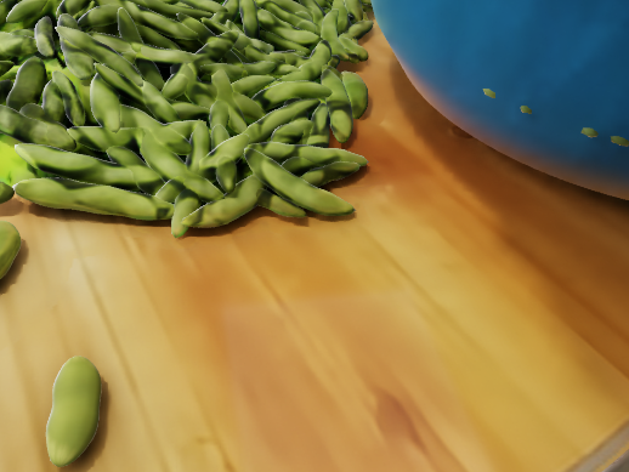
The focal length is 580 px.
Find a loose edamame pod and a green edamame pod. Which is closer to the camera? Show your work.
Loose edamame pod: at (1, 245), depth ≈ 20.1 cm
Green edamame pod: at (79, 387), depth ≈ 16.1 cm
Depths: 16.1 < 20.1
Closer to the camera: green edamame pod
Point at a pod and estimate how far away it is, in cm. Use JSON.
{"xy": [77, 113], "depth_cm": 25.0}
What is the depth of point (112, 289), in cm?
20.0
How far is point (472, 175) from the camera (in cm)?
28.1
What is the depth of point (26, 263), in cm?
20.5
